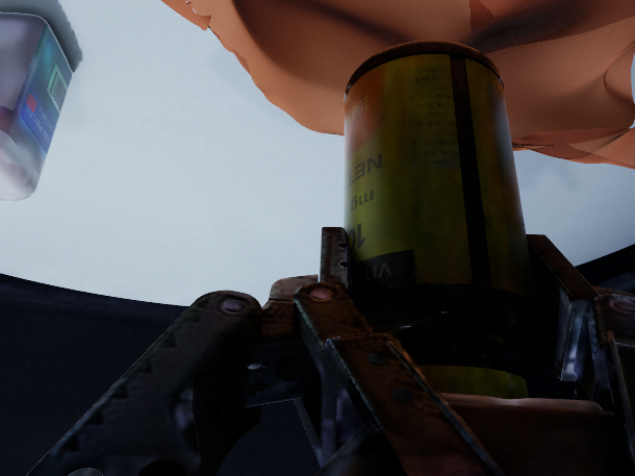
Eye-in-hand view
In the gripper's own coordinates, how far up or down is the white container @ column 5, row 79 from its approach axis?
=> Up by 1.2in.
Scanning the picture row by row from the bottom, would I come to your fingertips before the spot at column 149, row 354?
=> No.
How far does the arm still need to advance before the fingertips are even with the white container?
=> 5.5in.
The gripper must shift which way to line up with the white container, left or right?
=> Left.
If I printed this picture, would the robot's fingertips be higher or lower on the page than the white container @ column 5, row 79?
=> Lower.
